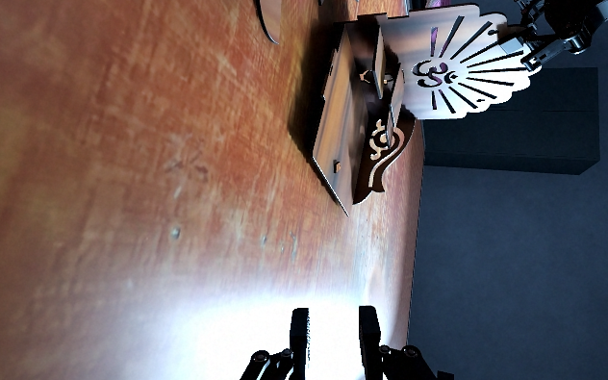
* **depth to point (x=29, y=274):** 0.131m
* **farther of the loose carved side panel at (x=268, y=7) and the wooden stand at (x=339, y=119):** the wooden stand
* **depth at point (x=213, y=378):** 0.241m
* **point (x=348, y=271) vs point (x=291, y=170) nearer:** point (x=291, y=170)
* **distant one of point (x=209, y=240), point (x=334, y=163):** point (x=334, y=163)
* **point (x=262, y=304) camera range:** 0.295m
